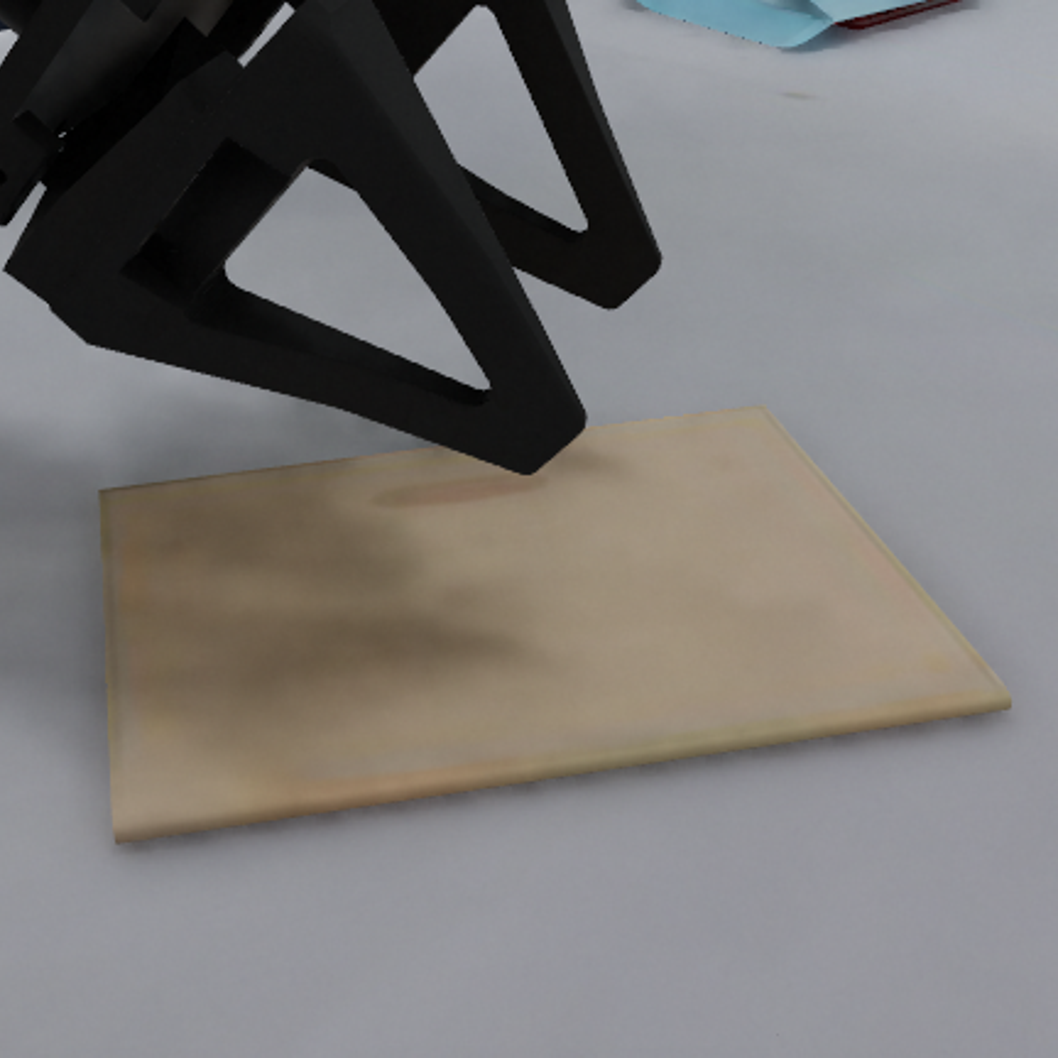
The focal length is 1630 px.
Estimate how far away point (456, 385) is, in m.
0.26
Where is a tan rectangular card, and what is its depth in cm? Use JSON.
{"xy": [481, 613], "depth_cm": 28.4}
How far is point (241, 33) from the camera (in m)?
0.33
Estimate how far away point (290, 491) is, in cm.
32.6
